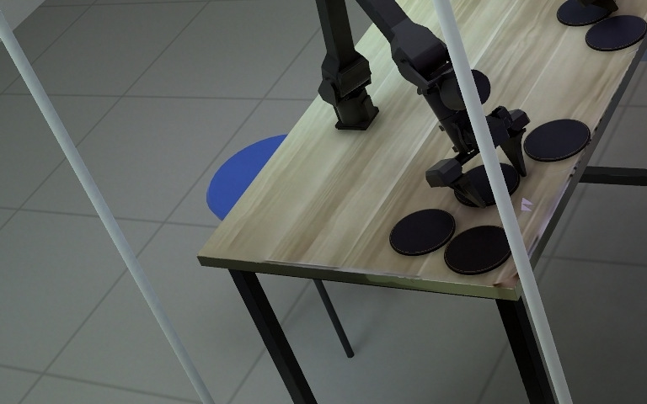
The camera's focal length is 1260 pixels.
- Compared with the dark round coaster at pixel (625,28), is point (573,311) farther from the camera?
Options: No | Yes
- Yes
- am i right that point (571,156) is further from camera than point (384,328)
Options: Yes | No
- No
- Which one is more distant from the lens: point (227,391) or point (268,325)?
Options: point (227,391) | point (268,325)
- point (227,391)
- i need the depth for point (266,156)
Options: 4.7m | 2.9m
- 2.9m
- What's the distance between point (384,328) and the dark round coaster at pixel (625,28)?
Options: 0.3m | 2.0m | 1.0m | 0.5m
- 1.0m
